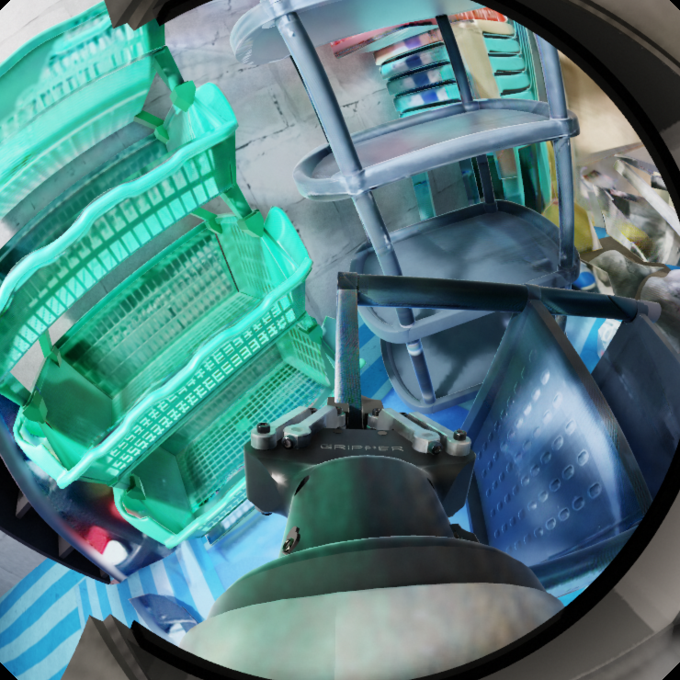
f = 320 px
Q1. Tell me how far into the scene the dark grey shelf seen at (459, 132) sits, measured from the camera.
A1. 39.4cm

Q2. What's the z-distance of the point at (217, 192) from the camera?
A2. 39.0cm

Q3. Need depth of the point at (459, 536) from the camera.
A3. 6.4cm

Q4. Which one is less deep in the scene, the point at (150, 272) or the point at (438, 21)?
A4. The point at (438, 21)

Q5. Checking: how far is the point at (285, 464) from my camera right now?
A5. 10.8cm

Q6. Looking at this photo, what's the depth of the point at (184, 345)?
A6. 65.2cm

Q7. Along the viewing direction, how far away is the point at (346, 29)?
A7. 35.1cm

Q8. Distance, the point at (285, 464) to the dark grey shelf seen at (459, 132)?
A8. 49.6cm

